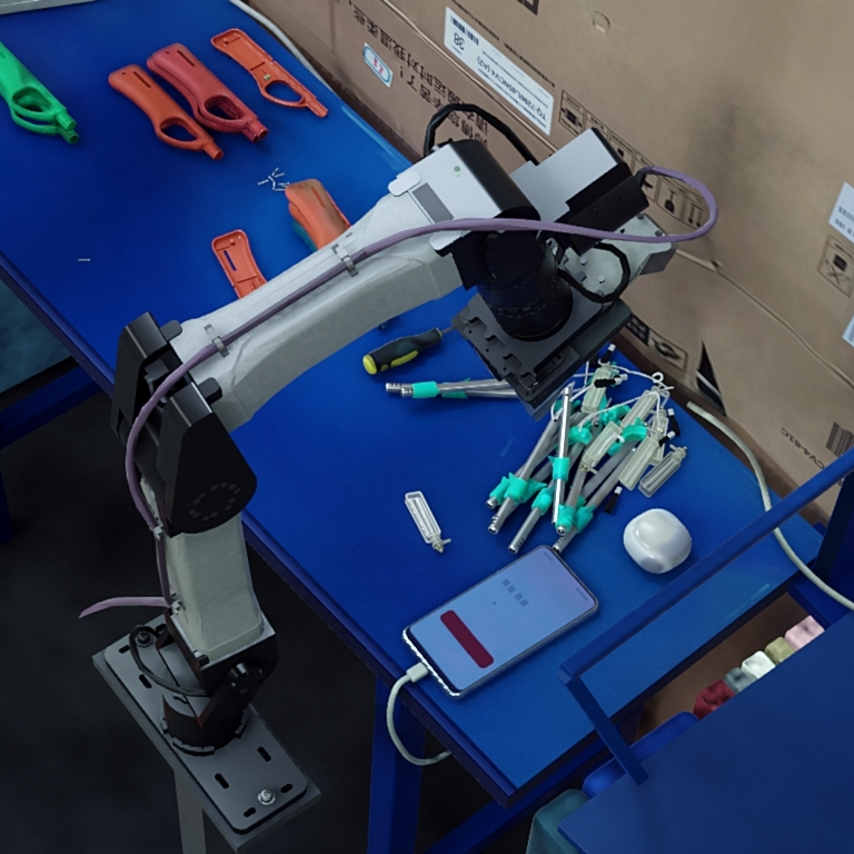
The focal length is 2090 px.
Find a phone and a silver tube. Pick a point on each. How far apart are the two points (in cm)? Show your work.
Phone: pixel (463, 652), depth ≈ 174.0 cm
Silver tube: pixel (587, 515), depth ≈ 182.5 cm
Gap in the image plane ≈ 15.4 cm
Depth gap = 182.5 − 174.0 = 8.5 cm
Straight-line distance = √(gap in the image plane² + depth gap²) = √(15.4² + 8.5²) = 17.6 cm
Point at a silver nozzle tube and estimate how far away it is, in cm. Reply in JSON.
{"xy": [416, 390], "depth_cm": 187.7}
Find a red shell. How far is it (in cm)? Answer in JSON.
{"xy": [207, 82], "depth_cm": 208.1}
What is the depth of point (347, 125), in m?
2.099
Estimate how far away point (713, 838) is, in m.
1.665
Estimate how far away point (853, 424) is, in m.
1.761
